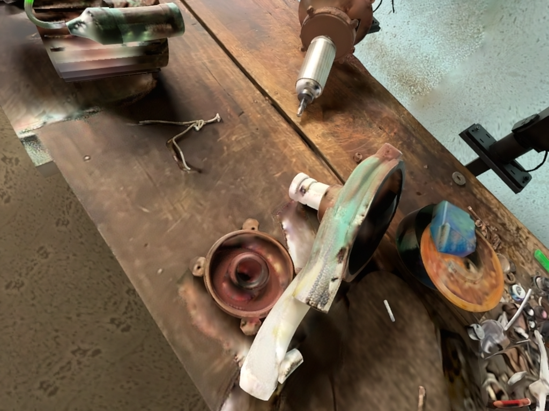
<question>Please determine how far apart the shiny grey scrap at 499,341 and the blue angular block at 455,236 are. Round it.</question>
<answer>approx 0.22 meters</answer>
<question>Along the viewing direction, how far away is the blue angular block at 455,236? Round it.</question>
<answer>0.44 meters.</answer>
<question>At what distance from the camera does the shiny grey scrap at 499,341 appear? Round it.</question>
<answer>0.48 meters.</answer>
